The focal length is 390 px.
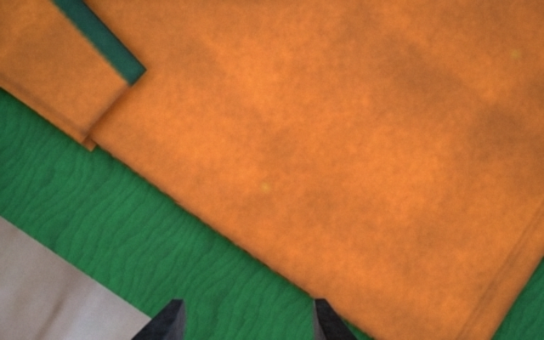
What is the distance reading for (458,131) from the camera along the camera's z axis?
249mm

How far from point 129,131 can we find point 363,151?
0.146 m

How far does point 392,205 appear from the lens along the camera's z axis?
24.4 cm

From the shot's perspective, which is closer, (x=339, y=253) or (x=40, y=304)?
(x=339, y=253)

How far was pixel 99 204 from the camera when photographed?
0.241 metres

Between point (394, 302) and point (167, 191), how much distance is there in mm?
157

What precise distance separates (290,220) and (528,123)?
16.6 centimetres

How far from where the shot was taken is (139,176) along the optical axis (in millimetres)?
243

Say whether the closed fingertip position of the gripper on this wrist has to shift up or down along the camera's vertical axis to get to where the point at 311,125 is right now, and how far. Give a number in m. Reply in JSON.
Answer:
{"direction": "up", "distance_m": 0.080}

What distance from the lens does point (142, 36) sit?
243mm

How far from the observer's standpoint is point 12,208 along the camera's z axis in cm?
23.9

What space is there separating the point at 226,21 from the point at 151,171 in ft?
0.346

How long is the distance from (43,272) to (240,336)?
0.597ft

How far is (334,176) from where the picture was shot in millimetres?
244

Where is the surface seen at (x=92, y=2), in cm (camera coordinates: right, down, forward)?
(-11.3, -10.5, 24.3)

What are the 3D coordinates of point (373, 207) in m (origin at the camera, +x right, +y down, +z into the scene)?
(0.064, 0.024, 0.244)

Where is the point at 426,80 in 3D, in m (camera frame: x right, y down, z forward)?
(0.099, -0.058, 0.250)

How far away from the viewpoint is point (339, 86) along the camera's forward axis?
0.247 metres

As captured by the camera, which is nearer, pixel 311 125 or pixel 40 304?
pixel 311 125

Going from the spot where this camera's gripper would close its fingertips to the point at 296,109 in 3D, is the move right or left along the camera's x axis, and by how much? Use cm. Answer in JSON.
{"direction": "right", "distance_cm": 2.3}

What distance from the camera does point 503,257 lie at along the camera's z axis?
0.246 metres

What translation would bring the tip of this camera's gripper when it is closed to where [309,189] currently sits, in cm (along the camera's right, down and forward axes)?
(3.2, -4.0, 10.1)

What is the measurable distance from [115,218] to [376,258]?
16.5 cm

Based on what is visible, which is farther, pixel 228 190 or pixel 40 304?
pixel 40 304

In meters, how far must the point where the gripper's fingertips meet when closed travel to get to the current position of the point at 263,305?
0.106
